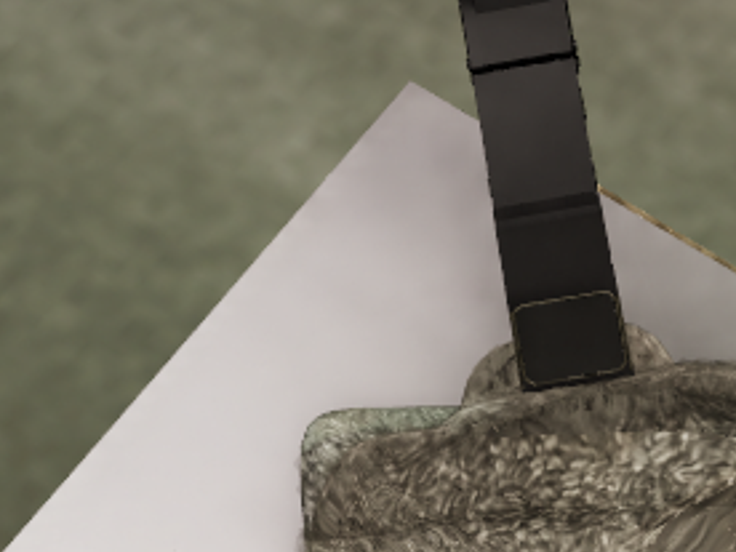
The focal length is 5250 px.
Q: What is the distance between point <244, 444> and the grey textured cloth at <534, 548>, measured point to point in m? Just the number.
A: 0.08
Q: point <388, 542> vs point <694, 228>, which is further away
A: point <694, 228>
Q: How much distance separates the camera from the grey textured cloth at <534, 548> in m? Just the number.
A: 1.27
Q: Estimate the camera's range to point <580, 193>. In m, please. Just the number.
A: 1.23
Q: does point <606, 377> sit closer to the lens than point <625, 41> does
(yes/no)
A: Yes.
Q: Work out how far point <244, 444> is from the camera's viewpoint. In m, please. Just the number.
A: 1.30
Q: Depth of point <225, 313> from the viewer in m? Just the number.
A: 1.32
